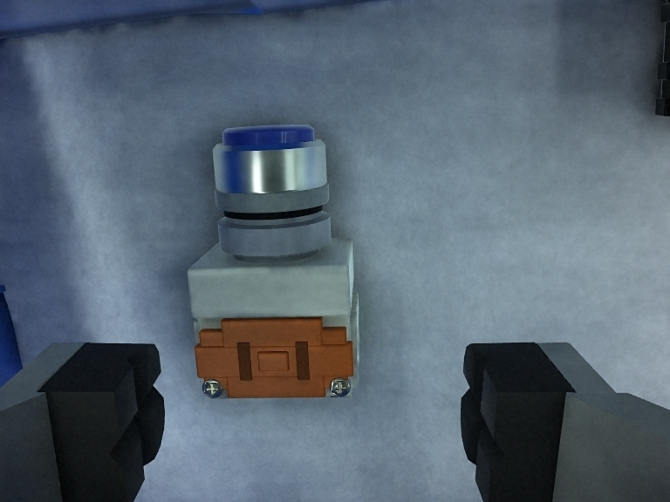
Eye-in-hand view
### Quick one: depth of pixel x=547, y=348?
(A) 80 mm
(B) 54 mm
(A) 80 mm

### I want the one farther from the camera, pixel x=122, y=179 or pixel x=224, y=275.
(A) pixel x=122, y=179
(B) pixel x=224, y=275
(A) pixel x=122, y=179

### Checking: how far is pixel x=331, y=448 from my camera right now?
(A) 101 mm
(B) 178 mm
(B) 178 mm

